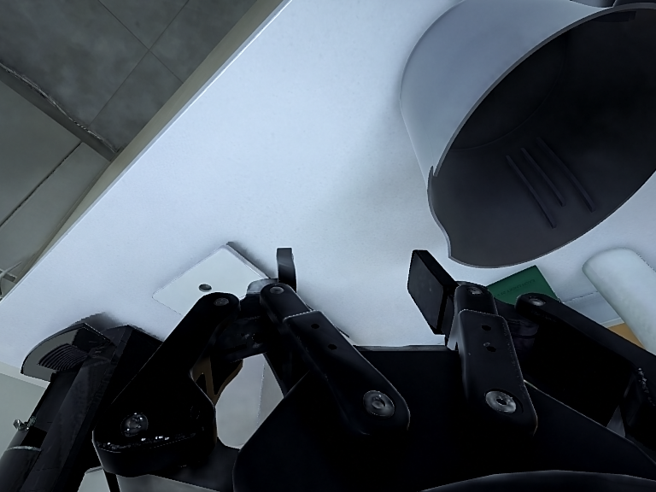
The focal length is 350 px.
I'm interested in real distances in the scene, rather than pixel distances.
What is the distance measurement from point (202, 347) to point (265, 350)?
0.103 feet

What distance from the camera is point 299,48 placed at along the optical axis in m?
0.317

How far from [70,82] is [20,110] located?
188 mm

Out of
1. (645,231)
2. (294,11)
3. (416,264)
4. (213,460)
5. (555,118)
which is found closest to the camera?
(213,460)

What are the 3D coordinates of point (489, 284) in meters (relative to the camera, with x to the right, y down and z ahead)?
(0.245, 0.060, 0.567)

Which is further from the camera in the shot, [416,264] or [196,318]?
[416,264]

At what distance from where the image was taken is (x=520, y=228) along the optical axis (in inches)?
12.15

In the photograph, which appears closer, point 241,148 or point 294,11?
point 294,11

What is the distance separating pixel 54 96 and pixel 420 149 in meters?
1.414

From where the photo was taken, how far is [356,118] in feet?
1.205

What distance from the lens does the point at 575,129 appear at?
322mm

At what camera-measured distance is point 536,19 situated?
0.715ft

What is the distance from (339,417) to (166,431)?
1.37 inches

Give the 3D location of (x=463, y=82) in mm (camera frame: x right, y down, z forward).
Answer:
(82, -101, 224)

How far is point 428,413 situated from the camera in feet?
0.257

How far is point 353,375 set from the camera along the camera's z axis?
0.077 m

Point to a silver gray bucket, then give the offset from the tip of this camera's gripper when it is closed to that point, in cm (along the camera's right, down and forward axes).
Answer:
(524, 122), offset (18.6, -13.4, 20.2)

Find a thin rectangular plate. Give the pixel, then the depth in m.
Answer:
[249,266], 0.488 m

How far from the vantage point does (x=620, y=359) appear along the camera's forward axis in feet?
0.318
